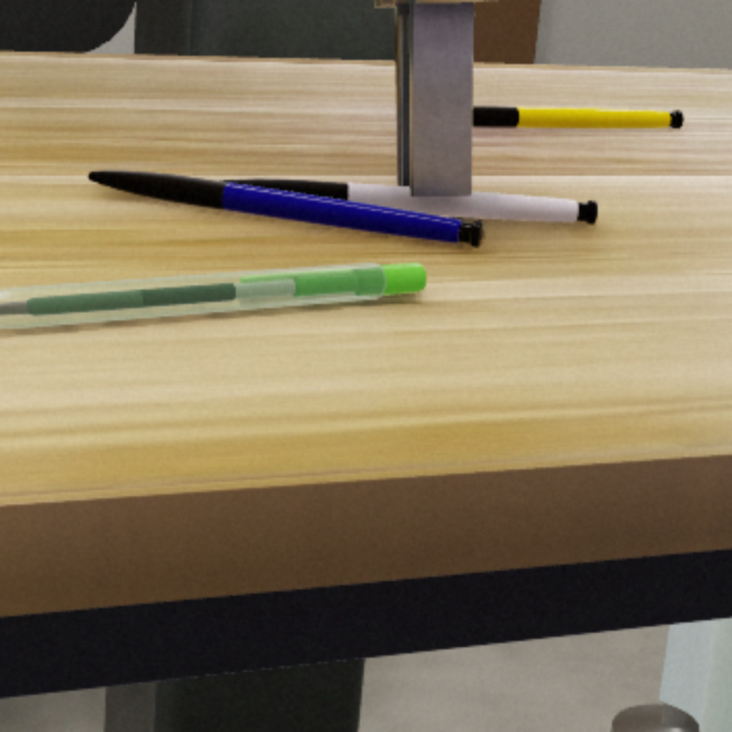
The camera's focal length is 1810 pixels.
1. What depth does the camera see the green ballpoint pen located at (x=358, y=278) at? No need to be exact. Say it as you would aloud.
fifty-two centimetres
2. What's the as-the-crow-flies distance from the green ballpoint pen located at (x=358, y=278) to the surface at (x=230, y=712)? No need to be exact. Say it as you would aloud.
eighty-two centimetres
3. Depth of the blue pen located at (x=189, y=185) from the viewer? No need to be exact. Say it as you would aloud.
sixty-three centimetres
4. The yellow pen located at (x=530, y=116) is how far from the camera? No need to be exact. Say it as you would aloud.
eighty-three centimetres
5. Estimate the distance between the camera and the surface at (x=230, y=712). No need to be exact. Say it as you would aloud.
one hundred twenty-nine centimetres
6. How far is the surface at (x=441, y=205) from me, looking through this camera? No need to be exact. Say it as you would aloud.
sixty-four centimetres
